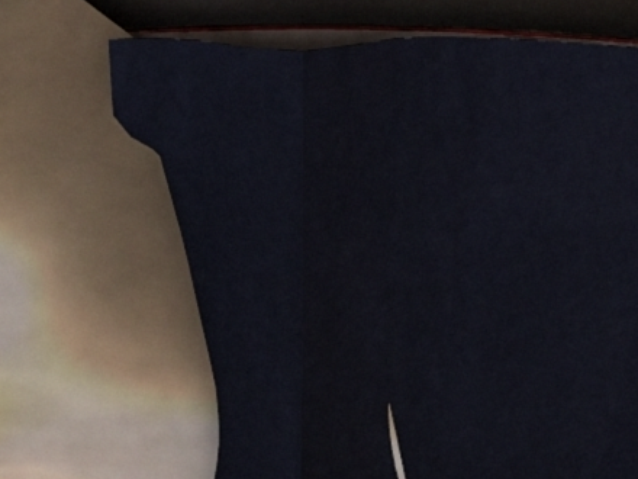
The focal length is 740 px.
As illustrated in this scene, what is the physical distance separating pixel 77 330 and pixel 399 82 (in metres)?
0.047

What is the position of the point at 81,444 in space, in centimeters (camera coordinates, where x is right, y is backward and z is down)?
(-3.1, -9.1, 2.7)

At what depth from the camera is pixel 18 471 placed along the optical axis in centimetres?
9.2

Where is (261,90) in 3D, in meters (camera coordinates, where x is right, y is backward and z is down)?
(-0.005, -0.069, -0.014)

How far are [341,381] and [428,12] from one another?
0.047m

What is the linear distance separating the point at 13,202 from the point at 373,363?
0.047 meters

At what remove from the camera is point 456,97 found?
8.1 centimetres

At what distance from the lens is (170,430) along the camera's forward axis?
0.092 meters

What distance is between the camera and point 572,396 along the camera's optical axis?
9.9cm

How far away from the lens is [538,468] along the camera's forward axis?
0.342 feet

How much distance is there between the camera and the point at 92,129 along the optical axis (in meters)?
0.080

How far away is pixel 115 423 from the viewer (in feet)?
0.296

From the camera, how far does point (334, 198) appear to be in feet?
0.245

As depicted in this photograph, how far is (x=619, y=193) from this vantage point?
0.088 m

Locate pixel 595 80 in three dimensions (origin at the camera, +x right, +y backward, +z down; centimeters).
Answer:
(3.2, -8.2, -1.9)
